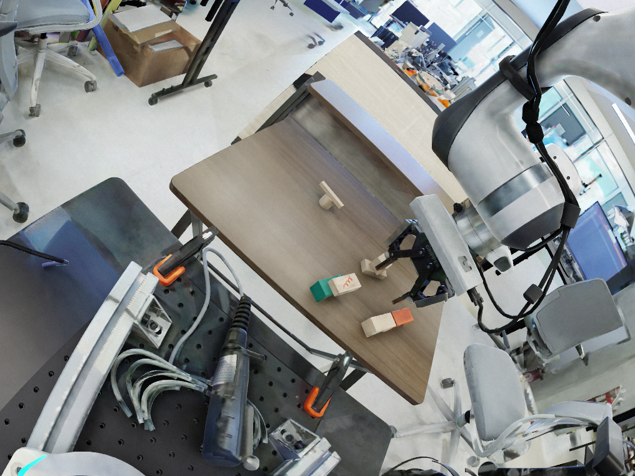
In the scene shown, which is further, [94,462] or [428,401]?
[428,401]

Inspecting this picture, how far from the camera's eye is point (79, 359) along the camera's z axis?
0.829 feet

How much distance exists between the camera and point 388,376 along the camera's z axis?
575mm

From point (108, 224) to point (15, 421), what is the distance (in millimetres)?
279

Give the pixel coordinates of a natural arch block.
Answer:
(385, 323)

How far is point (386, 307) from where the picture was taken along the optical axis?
2.231 ft

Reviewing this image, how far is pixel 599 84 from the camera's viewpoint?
183 millimetres

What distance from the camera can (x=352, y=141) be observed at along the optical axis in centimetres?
88.9

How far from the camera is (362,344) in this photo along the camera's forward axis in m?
0.584

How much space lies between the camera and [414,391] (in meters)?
0.589

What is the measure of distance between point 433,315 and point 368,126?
19.59 inches

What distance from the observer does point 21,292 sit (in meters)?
0.280

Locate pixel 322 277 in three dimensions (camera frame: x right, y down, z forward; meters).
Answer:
(0.009, 0.072, 0.620)

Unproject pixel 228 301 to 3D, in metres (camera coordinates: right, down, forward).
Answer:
(-0.125, 0.088, 0.453)

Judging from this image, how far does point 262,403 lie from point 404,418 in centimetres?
133.3

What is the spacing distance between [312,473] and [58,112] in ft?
5.612

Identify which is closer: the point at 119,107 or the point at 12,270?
the point at 12,270

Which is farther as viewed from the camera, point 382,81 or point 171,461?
point 382,81
